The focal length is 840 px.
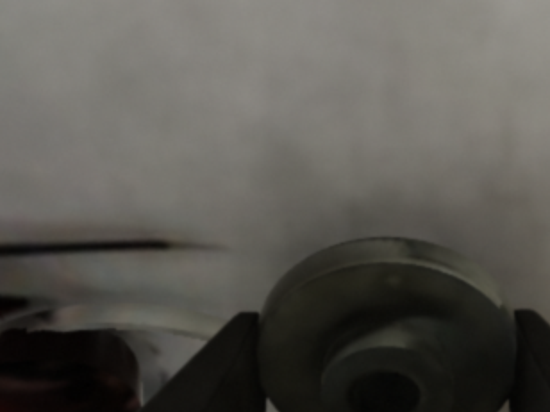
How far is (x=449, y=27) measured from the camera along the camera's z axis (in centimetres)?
11.1

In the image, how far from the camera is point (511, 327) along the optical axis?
0.106m

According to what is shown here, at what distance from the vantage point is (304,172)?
0.418 ft

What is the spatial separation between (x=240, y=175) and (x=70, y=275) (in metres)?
0.036

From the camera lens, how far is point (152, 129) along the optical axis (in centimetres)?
12.6

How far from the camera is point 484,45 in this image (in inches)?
4.42

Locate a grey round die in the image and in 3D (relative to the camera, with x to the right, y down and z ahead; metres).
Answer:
(404,380), at (0.018, 0.024, 0.114)

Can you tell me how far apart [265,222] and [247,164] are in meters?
0.011

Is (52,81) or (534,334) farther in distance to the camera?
(52,81)

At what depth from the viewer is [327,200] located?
0.427ft

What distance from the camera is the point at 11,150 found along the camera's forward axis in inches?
5.16

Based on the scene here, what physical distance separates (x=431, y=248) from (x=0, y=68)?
6.6 centimetres

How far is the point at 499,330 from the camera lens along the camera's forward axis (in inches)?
4.20

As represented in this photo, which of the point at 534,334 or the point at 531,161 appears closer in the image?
the point at 534,334

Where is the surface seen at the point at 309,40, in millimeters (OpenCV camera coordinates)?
(5, -23, 115)

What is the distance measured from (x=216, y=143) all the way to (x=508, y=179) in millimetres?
44

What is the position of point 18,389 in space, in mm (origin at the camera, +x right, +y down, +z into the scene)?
(-38, 28, 135)
